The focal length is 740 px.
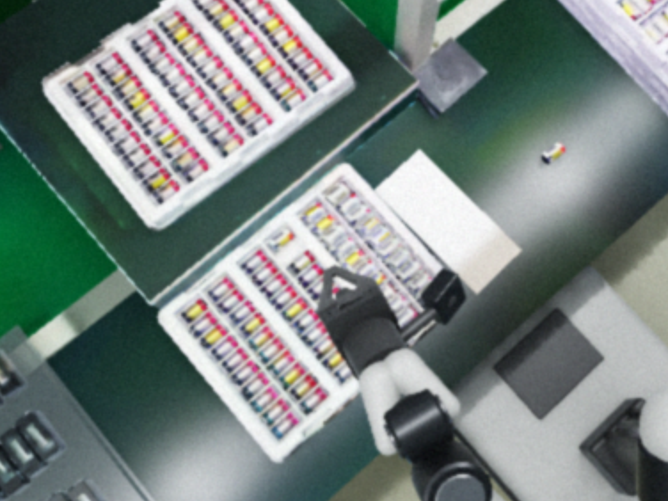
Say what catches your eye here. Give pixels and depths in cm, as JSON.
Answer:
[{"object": "dark green platform", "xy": [249, 201], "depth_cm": 103.3}, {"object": "grey metal post", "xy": [413, 2], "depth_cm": 97.2}, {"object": "white tray", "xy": [178, 116], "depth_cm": 103.7}]

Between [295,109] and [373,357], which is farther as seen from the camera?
[295,109]

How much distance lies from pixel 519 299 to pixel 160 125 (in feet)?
1.849

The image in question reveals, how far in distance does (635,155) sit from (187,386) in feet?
2.451

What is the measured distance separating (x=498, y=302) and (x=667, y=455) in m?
0.459

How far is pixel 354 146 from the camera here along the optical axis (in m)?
1.099

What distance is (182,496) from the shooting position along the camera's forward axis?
40.05 inches

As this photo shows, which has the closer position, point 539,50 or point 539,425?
point 539,50

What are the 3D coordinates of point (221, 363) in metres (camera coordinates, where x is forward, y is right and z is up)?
(1.045, -0.154, -0.155)

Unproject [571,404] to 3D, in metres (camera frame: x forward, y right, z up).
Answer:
(1.564, 0.509, -0.330)

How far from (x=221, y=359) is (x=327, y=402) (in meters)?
0.159

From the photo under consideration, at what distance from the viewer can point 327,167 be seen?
3.575ft

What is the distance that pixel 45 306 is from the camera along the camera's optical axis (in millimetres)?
1082

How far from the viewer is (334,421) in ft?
3.390

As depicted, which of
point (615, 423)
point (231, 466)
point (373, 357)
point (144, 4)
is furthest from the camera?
point (615, 423)

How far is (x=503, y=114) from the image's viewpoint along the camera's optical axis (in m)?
1.129

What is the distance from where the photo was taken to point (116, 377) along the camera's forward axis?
3.459 feet

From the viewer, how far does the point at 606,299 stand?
63.46 inches
